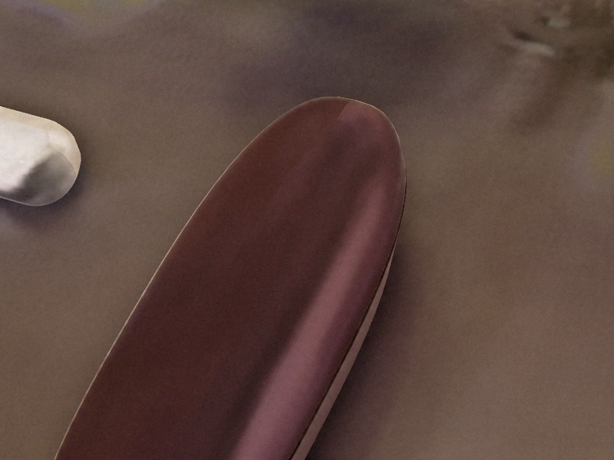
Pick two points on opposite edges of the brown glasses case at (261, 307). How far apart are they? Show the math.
Physical size ~ 5.2 cm
Endpoints: (164, 256), (355, 357)
Apparent size = sqrt((355 - 164)**2 + (357 - 256)**2) = 216 px
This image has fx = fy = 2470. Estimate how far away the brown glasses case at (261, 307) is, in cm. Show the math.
Distance = focal length * physical size / apparent size = 2470 * 5.2 / 216 = 59.5 cm
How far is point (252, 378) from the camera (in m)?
0.573
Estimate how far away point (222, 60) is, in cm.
68.9
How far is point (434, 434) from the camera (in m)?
0.604
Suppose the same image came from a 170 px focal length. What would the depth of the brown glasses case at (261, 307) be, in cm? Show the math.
Distance = focal length * physical size / apparent size = 170 * 5.2 / 216 = 4.1 cm
